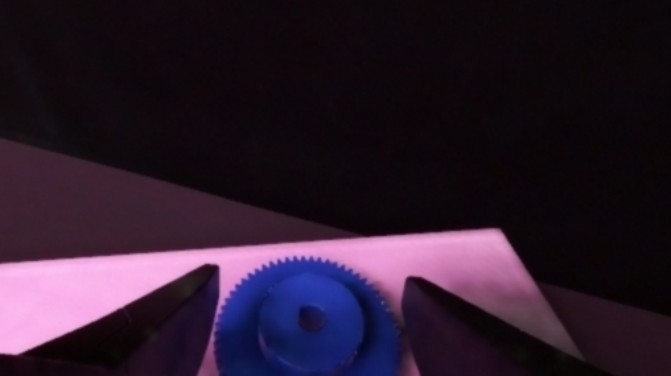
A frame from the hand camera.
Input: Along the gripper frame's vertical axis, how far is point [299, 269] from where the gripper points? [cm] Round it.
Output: down 1 centimetre
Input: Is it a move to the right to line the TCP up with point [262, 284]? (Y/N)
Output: N
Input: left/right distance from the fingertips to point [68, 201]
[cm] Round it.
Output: left 11 centimetres
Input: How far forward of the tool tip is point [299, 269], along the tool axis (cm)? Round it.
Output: 3 centimetres
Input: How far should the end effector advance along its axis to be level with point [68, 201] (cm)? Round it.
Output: 8 centimetres
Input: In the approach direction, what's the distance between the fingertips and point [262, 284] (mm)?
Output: 24 millimetres
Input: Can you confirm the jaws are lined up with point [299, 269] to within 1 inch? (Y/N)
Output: Y
